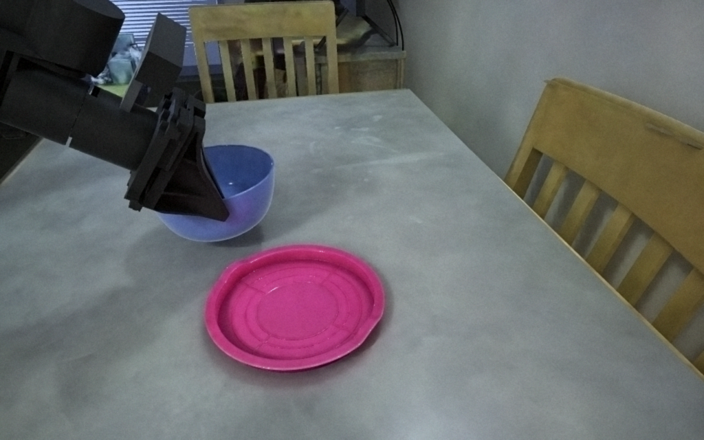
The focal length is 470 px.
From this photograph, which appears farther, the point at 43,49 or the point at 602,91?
the point at 602,91

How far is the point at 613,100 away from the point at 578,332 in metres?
0.310

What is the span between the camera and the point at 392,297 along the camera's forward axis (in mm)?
484

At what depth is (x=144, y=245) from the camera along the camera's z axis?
1.861 ft

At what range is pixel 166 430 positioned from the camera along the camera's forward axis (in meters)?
0.360

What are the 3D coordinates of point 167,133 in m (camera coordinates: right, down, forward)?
(-0.151, -0.071, 0.381)

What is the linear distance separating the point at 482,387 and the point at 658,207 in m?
0.295

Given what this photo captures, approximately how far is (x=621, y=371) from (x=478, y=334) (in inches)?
4.77

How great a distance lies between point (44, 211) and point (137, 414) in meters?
0.399

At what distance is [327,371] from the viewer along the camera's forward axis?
40.5 cm

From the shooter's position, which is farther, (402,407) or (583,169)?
(583,169)

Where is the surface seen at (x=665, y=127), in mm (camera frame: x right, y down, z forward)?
(343, -101, 508)

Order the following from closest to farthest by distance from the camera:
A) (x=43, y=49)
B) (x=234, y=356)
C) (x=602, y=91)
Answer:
(x=43, y=49), (x=234, y=356), (x=602, y=91)

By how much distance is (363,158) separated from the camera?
768 millimetres

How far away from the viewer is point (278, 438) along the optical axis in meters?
0.353

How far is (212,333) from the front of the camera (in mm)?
423

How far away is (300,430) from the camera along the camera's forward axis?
0.359 meters
